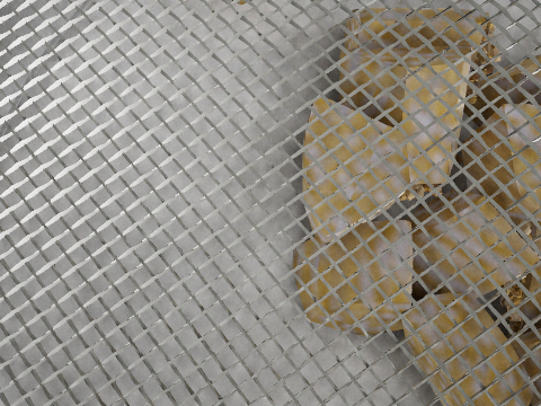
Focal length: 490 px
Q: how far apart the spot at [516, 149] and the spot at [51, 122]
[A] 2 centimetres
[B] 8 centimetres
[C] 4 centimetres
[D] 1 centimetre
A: B
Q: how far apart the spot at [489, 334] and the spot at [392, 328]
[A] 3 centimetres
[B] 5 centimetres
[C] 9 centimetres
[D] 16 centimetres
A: B
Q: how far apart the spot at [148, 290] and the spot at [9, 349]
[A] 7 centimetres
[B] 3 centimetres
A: B
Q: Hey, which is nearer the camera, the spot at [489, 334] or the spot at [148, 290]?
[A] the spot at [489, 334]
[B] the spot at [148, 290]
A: A
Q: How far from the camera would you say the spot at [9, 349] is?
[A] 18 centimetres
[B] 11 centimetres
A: B
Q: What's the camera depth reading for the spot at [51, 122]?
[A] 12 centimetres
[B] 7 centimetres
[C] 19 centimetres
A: B
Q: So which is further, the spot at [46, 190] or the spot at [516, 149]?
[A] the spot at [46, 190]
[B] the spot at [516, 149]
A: A
